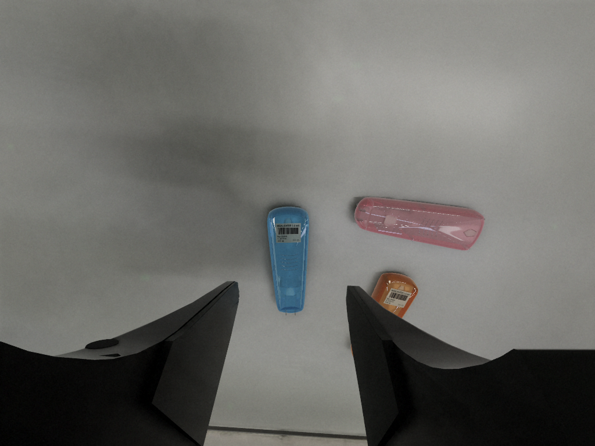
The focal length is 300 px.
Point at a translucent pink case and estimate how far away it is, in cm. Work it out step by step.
Location: (422, 215)
Endpoints: (370, 214), (481, 232)
Span in pixels = √((481 - 370)² + (232 - 214)²) = 112 px
Actual span ≈ 7.8 cm
Distance from the camera = focal length · actual span / span in pixels = 300 · 7.8 / 112 = 20.9 cm
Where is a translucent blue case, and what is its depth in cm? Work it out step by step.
Location: (284, 269)
Endpoints: (270, 258), (307, 258)
Span in pixels = 307 - 270 = 37 px
Actual span ≈ 2.6 cm
Distance from the camera = focal length · actual span / span in pixels = 300 · 2.6 / 37 = 21.1 cm
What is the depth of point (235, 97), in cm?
17.6
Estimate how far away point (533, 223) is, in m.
0.214
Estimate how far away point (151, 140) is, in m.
0.186
